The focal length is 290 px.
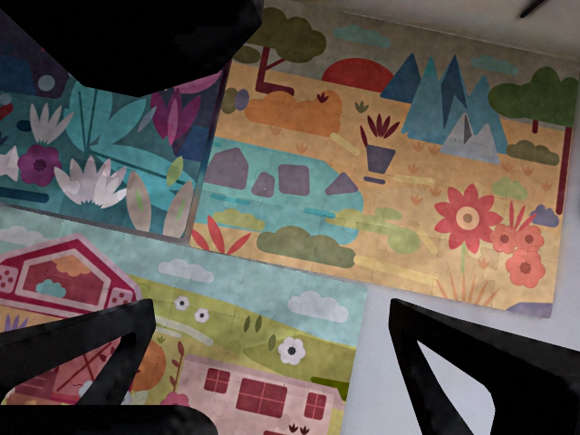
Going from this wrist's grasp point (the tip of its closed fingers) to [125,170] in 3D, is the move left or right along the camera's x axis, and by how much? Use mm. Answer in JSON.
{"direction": "left", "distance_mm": 130}

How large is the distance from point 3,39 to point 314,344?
37.0 centimetres

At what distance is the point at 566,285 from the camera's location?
243 millimetres

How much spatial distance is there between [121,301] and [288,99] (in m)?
0.217

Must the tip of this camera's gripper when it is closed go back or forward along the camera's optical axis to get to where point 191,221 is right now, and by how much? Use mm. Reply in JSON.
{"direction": "forward", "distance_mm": 122}

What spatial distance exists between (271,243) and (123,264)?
0.121 meters

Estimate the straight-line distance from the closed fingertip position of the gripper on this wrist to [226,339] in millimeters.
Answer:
132

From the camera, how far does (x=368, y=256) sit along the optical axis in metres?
0.240

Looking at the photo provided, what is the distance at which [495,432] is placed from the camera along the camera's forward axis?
0.060 m

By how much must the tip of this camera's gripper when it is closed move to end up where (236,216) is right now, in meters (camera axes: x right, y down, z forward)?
(-0.037, -0.041, 0.119)

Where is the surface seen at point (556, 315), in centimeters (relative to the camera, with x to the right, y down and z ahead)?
(22.6, 8.3, 24.0)

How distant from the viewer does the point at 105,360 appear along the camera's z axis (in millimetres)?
232

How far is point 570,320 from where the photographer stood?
240 millimetres

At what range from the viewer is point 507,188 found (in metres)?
0.247

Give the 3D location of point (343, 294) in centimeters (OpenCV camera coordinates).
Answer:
(4.4, 6.3, 23.8)

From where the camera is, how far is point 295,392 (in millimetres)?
231

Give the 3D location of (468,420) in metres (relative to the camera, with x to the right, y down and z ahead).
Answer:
(0.145, 0.165, 0.233)

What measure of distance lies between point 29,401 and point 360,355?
261mm

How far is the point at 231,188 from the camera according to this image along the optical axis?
244 millimetres

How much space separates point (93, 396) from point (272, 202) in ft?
0.563

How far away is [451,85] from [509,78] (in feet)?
0.177

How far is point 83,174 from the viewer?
0.244 metres
